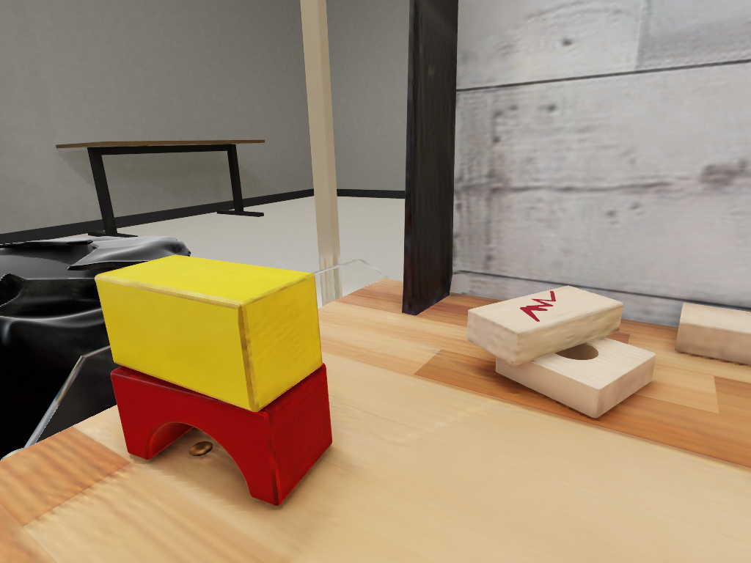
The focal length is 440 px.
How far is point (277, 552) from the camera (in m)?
0.11
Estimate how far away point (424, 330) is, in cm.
23.1
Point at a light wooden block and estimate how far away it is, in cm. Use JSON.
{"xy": [576, 372], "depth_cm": 16.0}
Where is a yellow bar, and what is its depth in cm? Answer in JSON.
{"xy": [251, 359], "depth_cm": 10.5}
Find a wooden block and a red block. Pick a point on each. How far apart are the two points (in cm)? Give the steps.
Wooden block: at (537, 330), depth ≈ 16.5 cm
Red block: at (152, 405), depth ≈ 12.9 cm
Gap in the image plane ≈ 12.7 cm
Depth gap = 16.5 - 12.9 = 3.6 cm
Total distance = √(gap in the image plane² + depth gap²) = √(12.7² + 3.6²) = 13.2 cm
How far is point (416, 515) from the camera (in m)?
0.12
